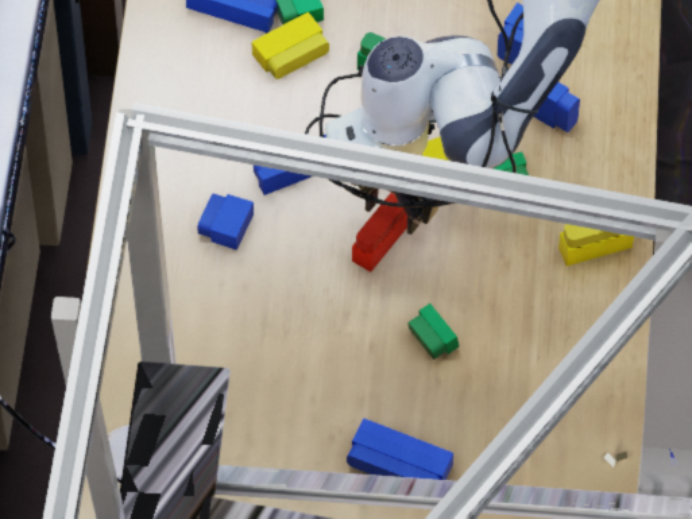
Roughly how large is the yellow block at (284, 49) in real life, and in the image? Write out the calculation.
True size ≈ 10.0 cm
Edges: (259, 63), (322, 30)
Size in the image = √((322 − 259)² + (63 − 30)²) = 71 px
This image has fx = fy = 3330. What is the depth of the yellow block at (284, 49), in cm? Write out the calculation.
Depth = focal length × true size / size in the image = 3330 × 10.0 / 71 = 469.0 cm
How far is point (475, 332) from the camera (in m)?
4.432
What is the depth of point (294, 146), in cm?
338.5
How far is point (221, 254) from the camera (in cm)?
451.8
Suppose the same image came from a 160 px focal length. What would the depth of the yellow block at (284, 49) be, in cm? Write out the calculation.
Depth = focal length × true size / size in the image = 160 × 10.0 / 71 = 22.5 cm
